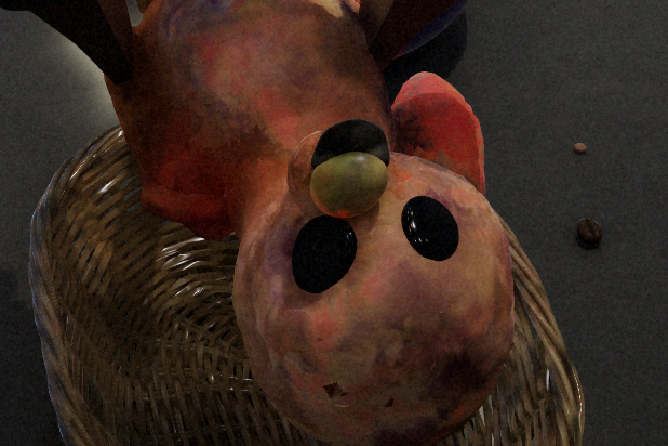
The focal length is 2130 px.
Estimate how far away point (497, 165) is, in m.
0.816
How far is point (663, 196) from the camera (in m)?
0.802
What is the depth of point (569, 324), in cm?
75.1
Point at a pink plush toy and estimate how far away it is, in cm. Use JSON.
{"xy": [373, 289], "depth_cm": 54.8}
